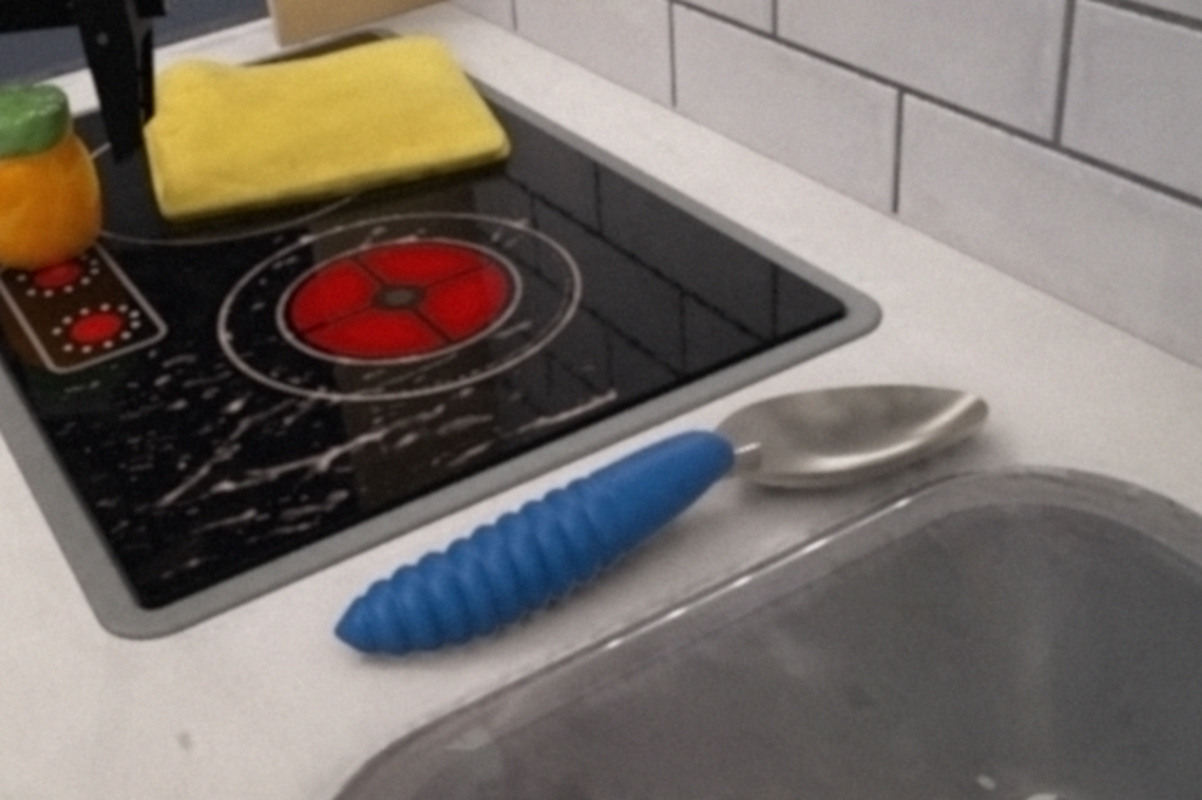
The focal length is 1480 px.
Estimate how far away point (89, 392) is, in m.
0.37
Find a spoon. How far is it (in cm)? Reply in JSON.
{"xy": [525, 544], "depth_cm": 27.7}
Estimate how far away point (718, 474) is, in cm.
29.3
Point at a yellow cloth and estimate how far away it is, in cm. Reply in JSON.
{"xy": [219, 123], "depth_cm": 49.2}
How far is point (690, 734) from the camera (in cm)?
27.3
